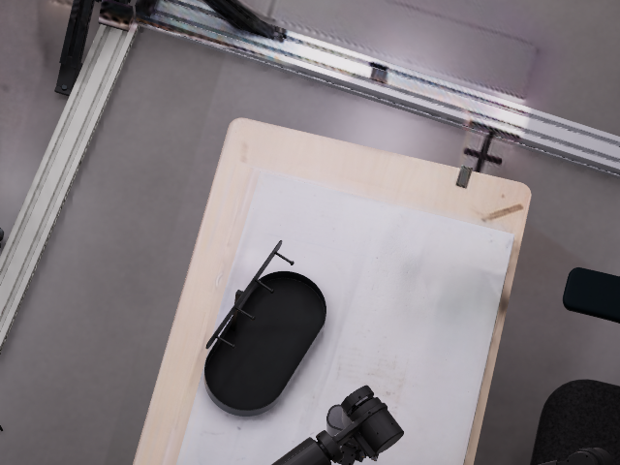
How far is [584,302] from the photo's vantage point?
438.2 cm

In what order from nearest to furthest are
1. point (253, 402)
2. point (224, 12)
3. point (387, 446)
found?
point (387, 446)
point (253, 402)
point (224, 12)

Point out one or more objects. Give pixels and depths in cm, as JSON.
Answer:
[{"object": "black stand", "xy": [277, 340], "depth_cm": 437.1}]

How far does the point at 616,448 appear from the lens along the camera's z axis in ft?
14.839

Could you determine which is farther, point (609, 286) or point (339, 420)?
point (609, 286)

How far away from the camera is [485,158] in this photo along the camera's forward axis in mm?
5274

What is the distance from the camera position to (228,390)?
4324 millimetres

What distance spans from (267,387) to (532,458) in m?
0.563

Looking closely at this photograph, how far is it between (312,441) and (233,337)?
55.0 cm

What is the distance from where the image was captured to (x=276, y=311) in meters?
4.396

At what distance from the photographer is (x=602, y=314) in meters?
4.381

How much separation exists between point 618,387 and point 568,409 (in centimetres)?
11.3

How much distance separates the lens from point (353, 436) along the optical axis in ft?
12.734

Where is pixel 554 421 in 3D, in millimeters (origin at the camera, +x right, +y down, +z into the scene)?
(470, 364, 4543)

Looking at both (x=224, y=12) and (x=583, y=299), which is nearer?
(x=583, y=299)

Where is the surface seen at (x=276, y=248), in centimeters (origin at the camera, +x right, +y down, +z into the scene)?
(-6.0, 2.9, 424.4)

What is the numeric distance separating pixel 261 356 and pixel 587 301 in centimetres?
61.3

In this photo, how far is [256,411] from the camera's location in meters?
4.289
